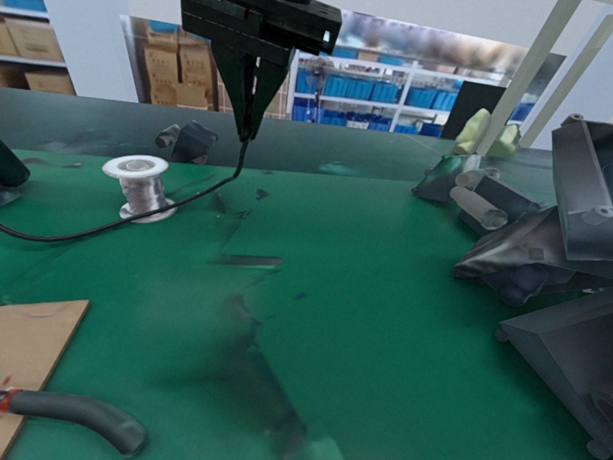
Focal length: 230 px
Of the two, the black cord @ (249, 113) and the surface at (501, 288), which is closest to the camera? Answer in JSON. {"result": "black cord @ (249, 113)"}
What distance separates the surface at (118, 415) from the camera, in centimeters? Round it. Answer in JSON. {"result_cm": 12}
Work out whether the surface at (170, 131) or the surface at (530, 228) is the more distant one. Answer in JSON. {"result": "surface at (170, 131)"}
Could you estimate how far the surface at (512, 263) is from the camera, in centimeters? Round it. Answer in JSON. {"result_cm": 22}
How far away does the surface at (209, 12) sit from the point where this was shot, in centimeters? Round it. Answer in JSON. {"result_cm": 13}
